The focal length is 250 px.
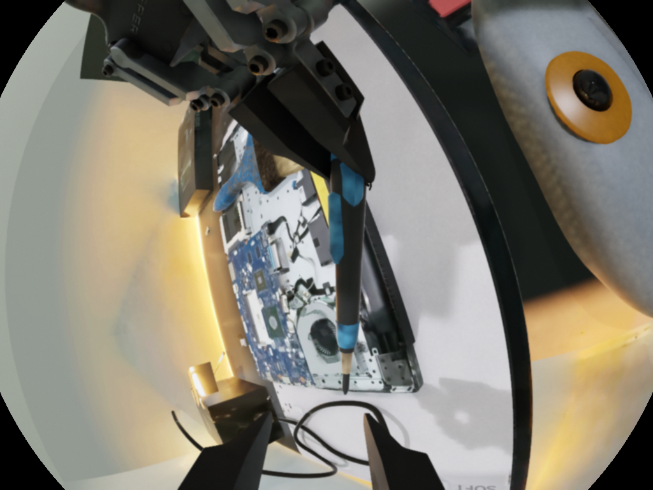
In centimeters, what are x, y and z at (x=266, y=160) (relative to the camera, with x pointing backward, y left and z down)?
(-25.6, 6.6, -9.3)

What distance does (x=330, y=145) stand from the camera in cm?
8.0

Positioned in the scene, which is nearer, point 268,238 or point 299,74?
point 299,74

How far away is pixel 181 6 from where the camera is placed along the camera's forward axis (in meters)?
0.034

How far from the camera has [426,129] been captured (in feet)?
0.506

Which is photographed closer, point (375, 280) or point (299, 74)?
point (299, 74)

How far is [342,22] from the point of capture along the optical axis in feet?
0.631

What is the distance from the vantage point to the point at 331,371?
0.214m

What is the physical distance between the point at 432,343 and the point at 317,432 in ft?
0.713

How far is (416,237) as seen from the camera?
16.8cm

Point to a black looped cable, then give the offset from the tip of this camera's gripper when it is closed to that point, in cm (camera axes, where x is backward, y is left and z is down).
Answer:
(301, 420), offset (-17.7, 2.8, 15.5)

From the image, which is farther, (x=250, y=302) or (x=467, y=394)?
(x=250, y=302)

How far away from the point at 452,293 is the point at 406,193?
78 mm

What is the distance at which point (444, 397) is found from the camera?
15.2 centimetres

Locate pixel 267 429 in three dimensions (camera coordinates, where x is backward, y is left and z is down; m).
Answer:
(-0.069, 0.021, 0.066)

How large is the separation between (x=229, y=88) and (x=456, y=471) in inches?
12.10

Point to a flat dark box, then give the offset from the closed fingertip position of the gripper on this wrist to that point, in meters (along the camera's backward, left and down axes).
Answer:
[196, 154], offset (-0.321, 0.241, -0.236)

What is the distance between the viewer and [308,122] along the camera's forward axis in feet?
0.233

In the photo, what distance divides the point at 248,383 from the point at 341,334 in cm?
35.0
